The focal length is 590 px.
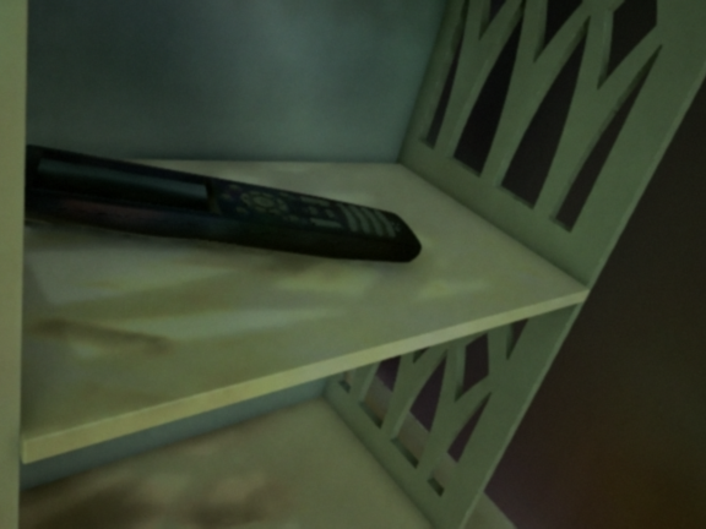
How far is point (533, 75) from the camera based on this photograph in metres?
0.451

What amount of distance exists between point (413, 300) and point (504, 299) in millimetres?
71

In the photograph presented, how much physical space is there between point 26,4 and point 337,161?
1.305ft

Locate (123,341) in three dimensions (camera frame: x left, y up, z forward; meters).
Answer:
(0.095, -0.032, 0.251)

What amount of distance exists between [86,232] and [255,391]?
0.443 ft

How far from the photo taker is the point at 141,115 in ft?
1.327

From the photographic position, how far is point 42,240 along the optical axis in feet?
0.982

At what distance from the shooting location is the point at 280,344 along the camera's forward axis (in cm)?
27.7

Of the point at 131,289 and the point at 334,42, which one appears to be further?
the point at 334,42

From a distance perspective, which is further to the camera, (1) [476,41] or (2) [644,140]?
(1) [476,41]

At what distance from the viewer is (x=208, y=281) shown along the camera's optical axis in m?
0.307

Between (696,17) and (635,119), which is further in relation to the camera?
(635,119)

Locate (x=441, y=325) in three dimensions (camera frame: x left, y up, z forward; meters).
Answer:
(-0.050, -0.034, 0.330)

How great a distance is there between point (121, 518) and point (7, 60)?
0.475 meters

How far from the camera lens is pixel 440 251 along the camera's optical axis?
0.418m

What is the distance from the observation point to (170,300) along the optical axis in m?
0.284

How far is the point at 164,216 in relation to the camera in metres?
0.306

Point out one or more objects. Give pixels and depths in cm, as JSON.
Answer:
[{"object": "black remote control", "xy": [121, 189], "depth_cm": 31.9}]
